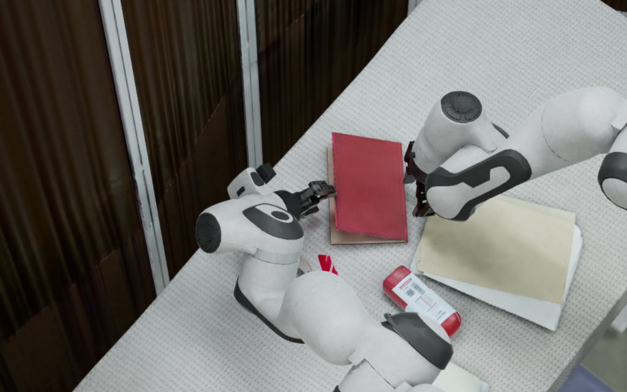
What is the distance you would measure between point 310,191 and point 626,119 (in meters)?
0.669

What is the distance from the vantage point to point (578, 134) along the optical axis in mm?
2465

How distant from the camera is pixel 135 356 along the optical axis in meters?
2.928

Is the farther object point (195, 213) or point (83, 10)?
point (195, 213)

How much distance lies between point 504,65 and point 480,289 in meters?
0.498

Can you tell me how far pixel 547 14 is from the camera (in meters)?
3.282

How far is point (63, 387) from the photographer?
3384mm

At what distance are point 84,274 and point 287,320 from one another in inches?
25.62

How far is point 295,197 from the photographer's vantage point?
2899mm

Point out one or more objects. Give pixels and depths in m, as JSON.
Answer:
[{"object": "red booklet", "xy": [379, 198], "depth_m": 3.047}]

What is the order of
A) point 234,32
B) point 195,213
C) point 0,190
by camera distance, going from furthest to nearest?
point 195,213
point 234,32
point 0,190

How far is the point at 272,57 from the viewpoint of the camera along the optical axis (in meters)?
3.420

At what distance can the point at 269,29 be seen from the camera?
130.55 inches

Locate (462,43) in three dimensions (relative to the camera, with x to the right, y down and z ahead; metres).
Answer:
(0.298, -0.304, 3.247)

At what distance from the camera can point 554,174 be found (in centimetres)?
310.7

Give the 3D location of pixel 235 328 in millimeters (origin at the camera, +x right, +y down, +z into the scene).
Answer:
(-142, 241, 2954)

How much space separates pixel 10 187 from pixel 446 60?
98.5cm
